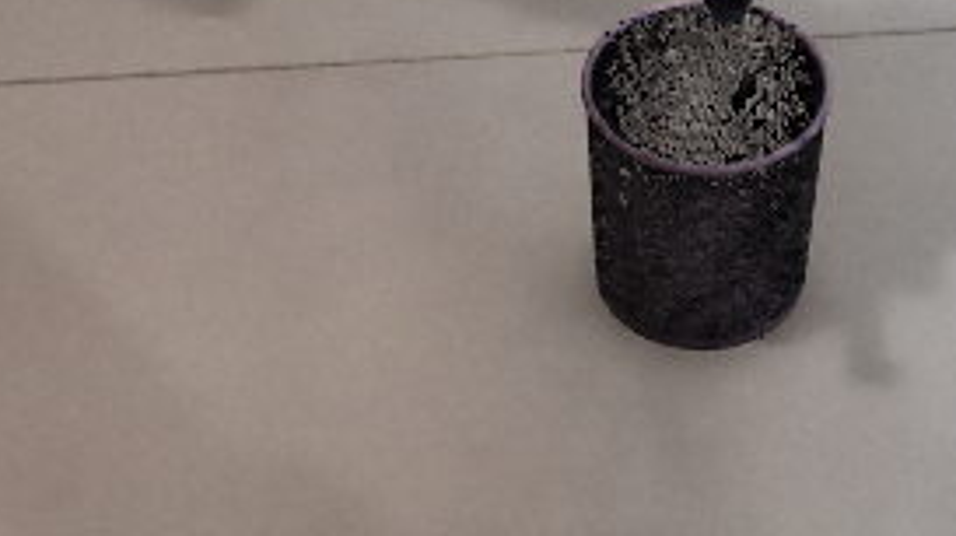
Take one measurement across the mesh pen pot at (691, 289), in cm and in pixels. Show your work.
True size: about 8.3 cm
Opposite edges: (588, 175), (818, 175)
Size in the image = 818 - 588 = 230 px
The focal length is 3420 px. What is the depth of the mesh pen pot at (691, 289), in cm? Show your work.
Depth = focal length * true size / size in the image = 3420 * 8.3 / 230 = 123.4 cm
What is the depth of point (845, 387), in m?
1.25
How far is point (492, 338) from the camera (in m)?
1.26
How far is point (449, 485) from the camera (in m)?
1.21
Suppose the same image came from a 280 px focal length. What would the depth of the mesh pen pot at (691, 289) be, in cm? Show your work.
Depth = focal length * true size / size in the image = 280 * 8.3 / 230 = 10.1 cm
